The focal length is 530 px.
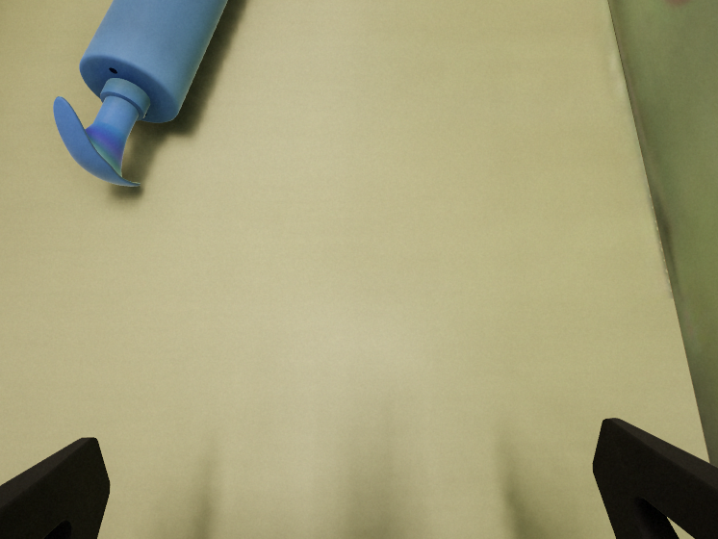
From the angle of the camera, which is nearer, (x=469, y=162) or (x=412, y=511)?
(x=412, y=511)

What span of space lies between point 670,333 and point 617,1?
170 mm

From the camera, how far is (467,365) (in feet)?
0.683

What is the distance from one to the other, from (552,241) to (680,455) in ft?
0.492

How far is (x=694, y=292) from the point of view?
0.215 metres

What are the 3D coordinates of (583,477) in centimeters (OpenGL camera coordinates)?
(8.3, -7.7, -19.4)

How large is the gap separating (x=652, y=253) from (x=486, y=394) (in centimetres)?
9.5

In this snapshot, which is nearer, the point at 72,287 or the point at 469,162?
the point at 72,287

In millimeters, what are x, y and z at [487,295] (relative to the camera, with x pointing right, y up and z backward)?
(53, -11, -218)

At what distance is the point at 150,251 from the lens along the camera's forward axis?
0.224 meters

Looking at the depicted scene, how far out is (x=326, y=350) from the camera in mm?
210

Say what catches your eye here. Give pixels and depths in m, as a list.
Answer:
- blue hand air pump [153, 35]: 0.207 m

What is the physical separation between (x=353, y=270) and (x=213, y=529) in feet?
0.360

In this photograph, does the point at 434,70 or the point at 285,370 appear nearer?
the point at 285,370

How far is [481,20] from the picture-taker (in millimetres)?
267

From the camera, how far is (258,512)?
0.190 m

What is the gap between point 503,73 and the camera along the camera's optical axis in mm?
256

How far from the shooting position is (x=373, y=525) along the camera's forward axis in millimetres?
189
